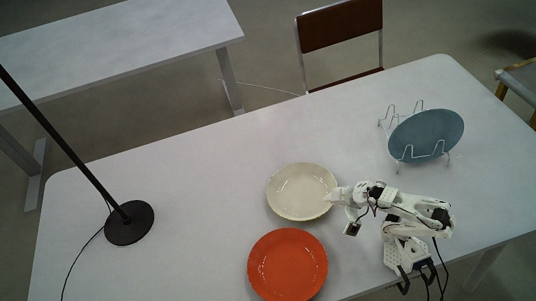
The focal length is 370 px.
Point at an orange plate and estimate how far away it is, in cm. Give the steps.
Location: (292, 271)
Edges: (247, 264), (327, 264)
Size in the image = 327 - 247 = 80 px
Physical size ~ 19.9 cm
Depth = focal length * physical size / size in the image = 370 * 19.9 / 80 = 92.0 cm
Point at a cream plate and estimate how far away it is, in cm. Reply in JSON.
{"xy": [300, 184], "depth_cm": 109.3}
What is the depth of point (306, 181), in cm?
109.6
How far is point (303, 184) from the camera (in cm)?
109.1
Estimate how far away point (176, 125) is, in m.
2.430
